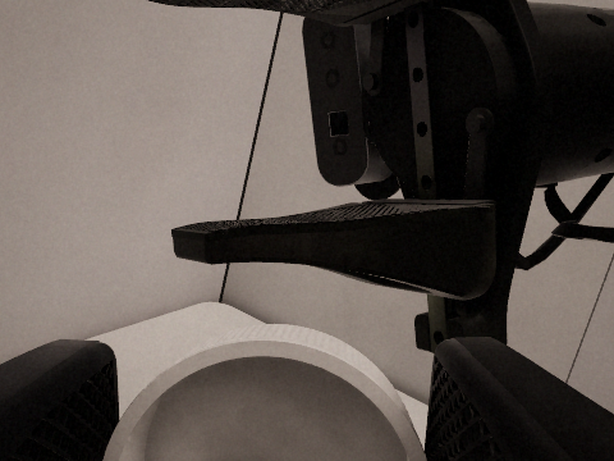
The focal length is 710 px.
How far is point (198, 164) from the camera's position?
73.8cm

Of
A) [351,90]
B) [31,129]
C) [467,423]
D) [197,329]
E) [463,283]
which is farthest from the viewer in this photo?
[197,329]

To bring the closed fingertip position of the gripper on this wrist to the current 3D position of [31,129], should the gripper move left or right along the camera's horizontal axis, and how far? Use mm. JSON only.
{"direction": "left", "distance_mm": 212}

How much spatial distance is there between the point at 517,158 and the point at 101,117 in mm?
489

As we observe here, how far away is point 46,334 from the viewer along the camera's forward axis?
644 mm

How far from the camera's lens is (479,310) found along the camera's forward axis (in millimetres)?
203

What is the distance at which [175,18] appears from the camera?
641mm

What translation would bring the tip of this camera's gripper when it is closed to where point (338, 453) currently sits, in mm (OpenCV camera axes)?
(7, 3, 4)

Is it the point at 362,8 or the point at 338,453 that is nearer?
the point at 338,453

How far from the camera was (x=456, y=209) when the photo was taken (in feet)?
0.570

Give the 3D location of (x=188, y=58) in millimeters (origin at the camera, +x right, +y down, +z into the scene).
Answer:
(-112, -163, 672)

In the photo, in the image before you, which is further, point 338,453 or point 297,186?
point 297,186

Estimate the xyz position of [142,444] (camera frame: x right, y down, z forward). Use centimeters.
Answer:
(-1.7, 2.3, 7.5)

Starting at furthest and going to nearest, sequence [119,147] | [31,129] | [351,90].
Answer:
[119,147] → [31,129] → [351,90]

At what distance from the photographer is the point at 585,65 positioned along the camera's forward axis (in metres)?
0.195

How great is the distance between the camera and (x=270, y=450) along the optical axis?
76 millimetres

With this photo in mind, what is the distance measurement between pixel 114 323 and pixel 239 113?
10.10 inches

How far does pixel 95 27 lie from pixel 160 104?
0.106m

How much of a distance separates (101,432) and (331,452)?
2.4 cm

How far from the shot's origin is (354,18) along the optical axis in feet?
0.673

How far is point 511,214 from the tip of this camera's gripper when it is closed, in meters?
0.136

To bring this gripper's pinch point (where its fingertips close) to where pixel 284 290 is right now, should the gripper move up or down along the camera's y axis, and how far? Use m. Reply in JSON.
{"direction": "down", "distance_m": 0.047}

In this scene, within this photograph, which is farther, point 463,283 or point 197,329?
point 197,329

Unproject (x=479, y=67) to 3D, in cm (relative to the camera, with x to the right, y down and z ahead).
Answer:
(4.4, -4.2, 18.2)

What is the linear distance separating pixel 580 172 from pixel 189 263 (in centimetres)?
60.7

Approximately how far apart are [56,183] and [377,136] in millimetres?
443

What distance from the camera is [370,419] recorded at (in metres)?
0.075
